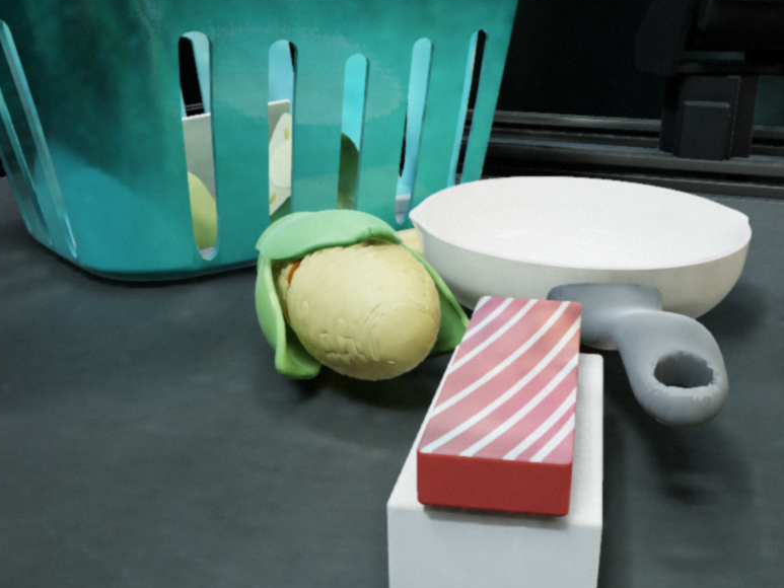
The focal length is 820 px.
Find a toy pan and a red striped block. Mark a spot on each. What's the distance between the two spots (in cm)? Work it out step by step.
Toy pan: at (570, 231), depth: about 34.6 cm
Red striped block: at (478, 456), depth: about 13.0 cm
Difference across the image: about 7.3 cm
Depth difference = 34.6 - 13.0 = 21.6 cm
Straight-line distance = sqrt(difference across the image^2 + depth difference^2) = sqrt(7.3^2 + 21.6^2) = 22.8 cm
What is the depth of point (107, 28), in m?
0.254
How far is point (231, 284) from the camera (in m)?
0.312
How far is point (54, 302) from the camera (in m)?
0.288
